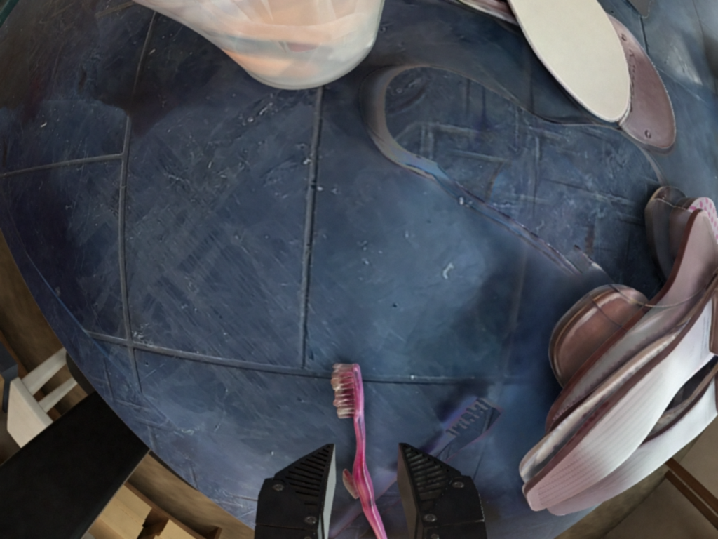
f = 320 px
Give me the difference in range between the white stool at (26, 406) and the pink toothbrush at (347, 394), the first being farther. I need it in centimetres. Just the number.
29.9
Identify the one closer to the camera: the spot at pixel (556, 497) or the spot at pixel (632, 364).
spot at pixel (632, 364)
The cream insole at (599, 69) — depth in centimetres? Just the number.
14.0
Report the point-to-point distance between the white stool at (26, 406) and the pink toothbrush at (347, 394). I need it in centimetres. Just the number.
97.4
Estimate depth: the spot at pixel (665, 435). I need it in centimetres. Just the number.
15.3
